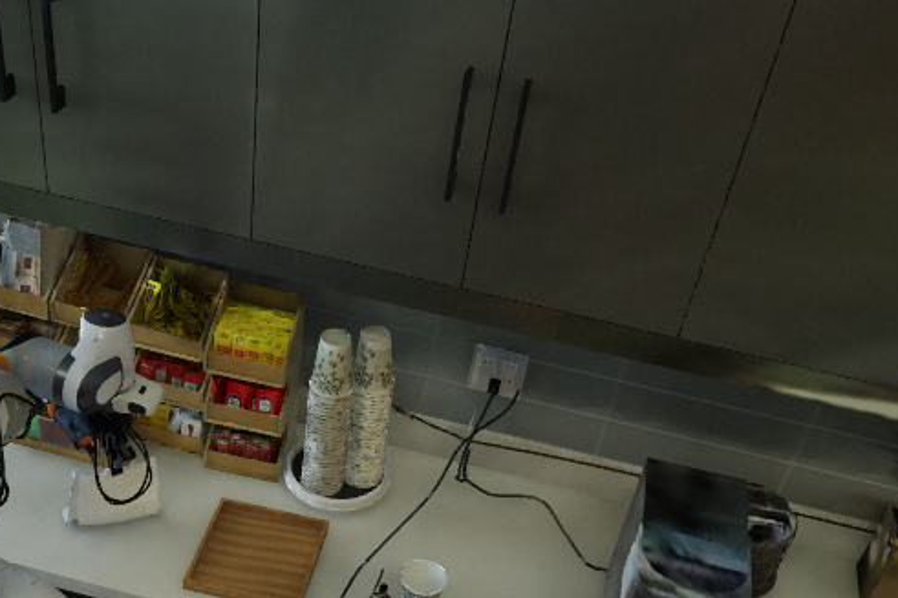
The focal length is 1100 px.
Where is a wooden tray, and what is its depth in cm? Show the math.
Position in the image: (269, 547)
Edges: (208, 542), (309, 565)
Apparent size = √((309 − 208)² + (565 − 542)²) = 104 px
Actual size ≈ 20.7 cm
Distance = focal length × actual size ÷ apparent size = 1100 × 20.7 ÷ 104 = 218.9 cm
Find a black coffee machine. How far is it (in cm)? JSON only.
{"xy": [692, 553], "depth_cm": 190.9}
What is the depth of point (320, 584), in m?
2.18
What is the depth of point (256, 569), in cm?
217.7
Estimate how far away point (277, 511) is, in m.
2.28
